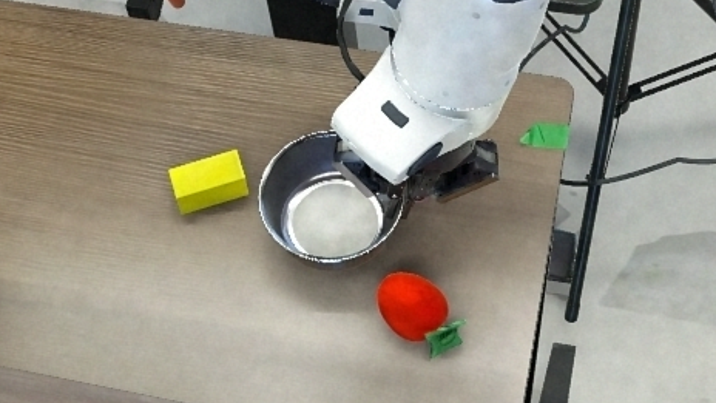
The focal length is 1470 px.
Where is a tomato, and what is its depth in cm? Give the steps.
Position in the image: (426, 311)
Opposite edges: (384, 278), (453, 347)
Size in the image = sqrt((453 - 384)**2 + (347 - 278)**2) = 98 px
True size ~ 7.6 cm
Distance = focal length * true size / size in the image = 1470 * 7.6 / 98 = 114.0 cm
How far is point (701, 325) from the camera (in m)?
1.886
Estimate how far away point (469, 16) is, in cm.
90.1
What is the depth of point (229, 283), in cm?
120.2
